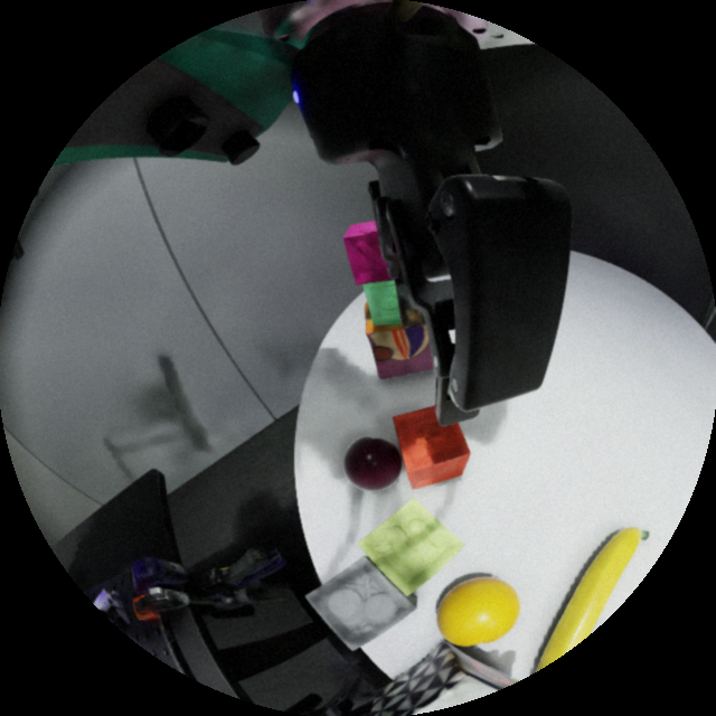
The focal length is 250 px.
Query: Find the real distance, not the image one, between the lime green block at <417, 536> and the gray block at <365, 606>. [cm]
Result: Measured point to point, the lime green block at <417, 536> and the gray block at <365, 606> are 6.3 centimetres apart.
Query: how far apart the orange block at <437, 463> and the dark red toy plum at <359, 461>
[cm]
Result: The direct distance between the orange block at <437, 463> and the dark red toy plum at <359, 461> works out to 6.4 centimetres.
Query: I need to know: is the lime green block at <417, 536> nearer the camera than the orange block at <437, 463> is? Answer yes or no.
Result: yes
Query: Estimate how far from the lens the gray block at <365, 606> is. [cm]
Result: The gray block at <365, 606> is at a depth of 10.3 centimetres.
